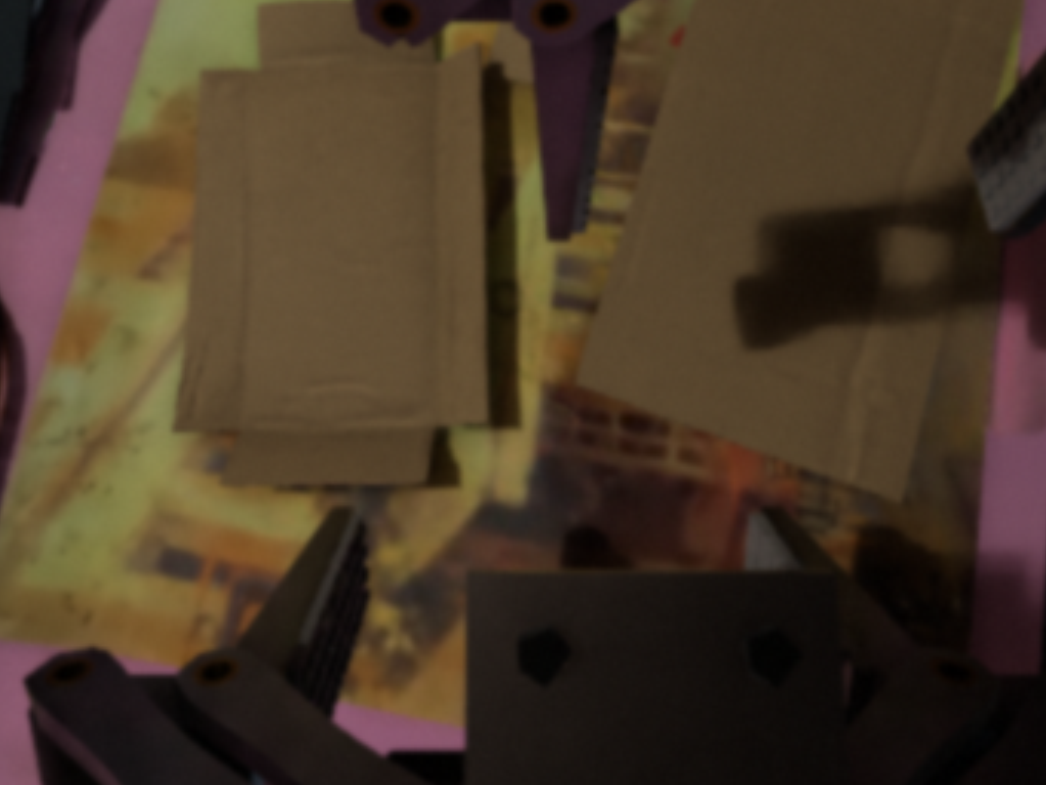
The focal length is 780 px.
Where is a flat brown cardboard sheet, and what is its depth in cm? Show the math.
Pixel: (786, 41)
Edge pixels: (650, 143), (962, 239)
Size in pixels = sqrt((962 - 650)^2 + (239 - 143)^2) = 326 px
True size: about 11.7 cm
Distance = focal length * true size / size in pixels = 780 * 11.7 / 326 = 28.0 cm
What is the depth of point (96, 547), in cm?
26.4
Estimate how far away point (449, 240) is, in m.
0.272
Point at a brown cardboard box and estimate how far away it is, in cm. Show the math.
Pixel: (326, 338)
Edge pixels: (331, 0), (331, 484)
Size in pixels = 484 - 0 = 484 px
True size: about 17.4 cm
Distance = focal length * true size / size in pixels = 780 * 17.4 / 484 = 28.0 cm
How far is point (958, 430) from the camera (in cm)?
27.0
